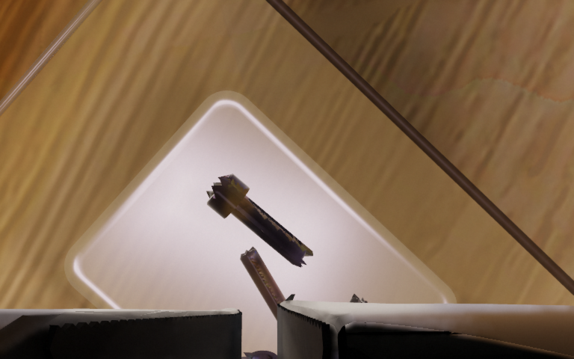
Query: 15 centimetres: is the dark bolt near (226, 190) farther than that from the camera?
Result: no
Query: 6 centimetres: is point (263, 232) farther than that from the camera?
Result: yes
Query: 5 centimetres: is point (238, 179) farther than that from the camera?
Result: yes
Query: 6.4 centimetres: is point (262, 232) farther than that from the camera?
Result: yes
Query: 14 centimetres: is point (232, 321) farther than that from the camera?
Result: no
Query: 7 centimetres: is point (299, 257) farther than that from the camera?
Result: yes
